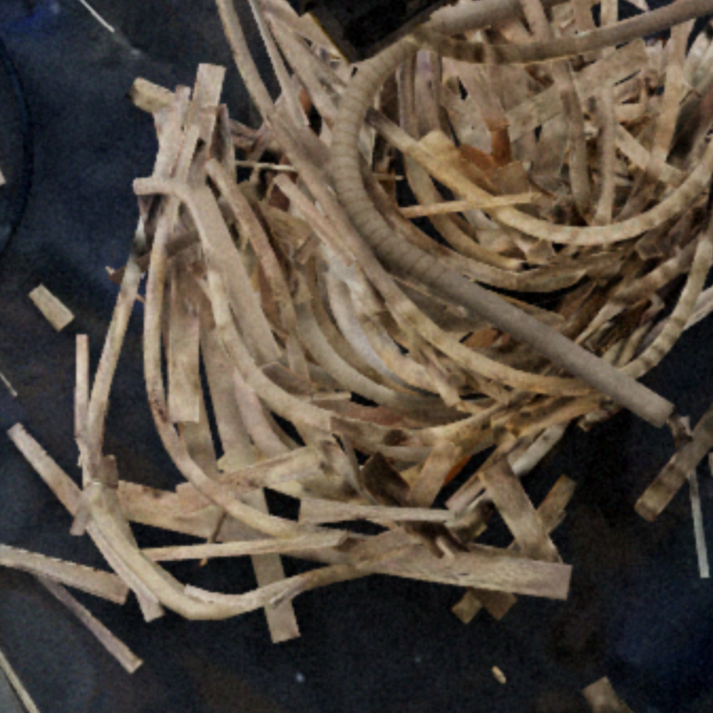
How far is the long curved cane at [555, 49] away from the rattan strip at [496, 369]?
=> 12.9 cm
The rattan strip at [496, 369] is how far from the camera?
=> 113.5 cm
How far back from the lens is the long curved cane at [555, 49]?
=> 108.7 cm
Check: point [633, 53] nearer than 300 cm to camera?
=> yes
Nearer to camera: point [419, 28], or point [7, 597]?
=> point [419, 28]
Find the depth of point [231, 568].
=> 126.8 cm
